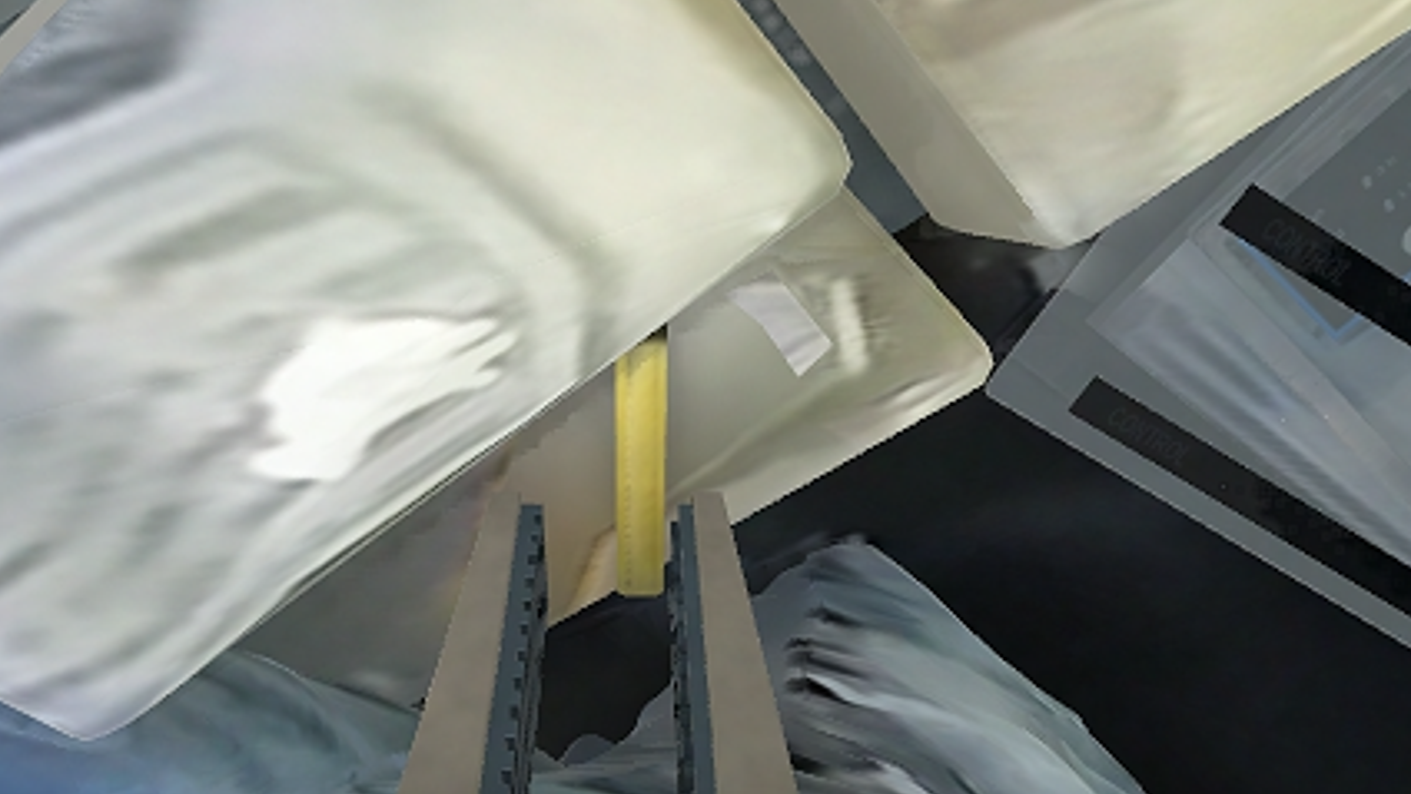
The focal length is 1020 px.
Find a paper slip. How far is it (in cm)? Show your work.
Location: (771, 297)
Endpoints: (749, 282), (817, 358)
Apparent span = √((817 − 749)² + (358 − 282)²) = 102 px
Real span ≈ 2.1 cm
Depth = focal length × real span ÷ apparent span = 1020 × 2.1 ÷ 102 = 21.0 cm
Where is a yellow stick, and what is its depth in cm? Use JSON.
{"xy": [642, 453], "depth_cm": 20.5}
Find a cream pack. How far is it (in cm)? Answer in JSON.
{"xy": [313, 18], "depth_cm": 12.9}
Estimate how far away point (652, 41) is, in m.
0.13
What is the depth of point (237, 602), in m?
0.15
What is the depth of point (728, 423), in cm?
21.0
